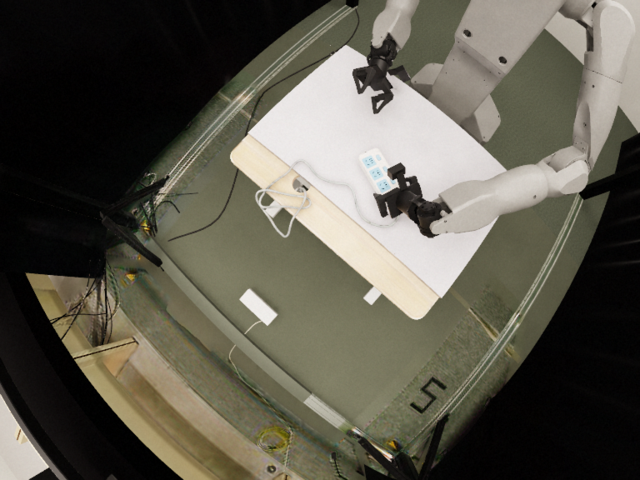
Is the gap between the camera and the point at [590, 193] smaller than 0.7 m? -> nope
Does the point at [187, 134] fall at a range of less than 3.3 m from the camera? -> yep
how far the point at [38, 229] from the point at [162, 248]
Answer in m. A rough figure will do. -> It's about 0.7 m.
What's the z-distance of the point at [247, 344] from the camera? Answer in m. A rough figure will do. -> 1.4 m from the camera.
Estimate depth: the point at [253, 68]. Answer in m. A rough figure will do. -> Around 1.7 m.
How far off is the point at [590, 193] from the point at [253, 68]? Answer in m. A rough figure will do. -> Looks like 2.4 m.
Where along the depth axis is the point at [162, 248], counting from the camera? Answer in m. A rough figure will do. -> 1.5 m or so.
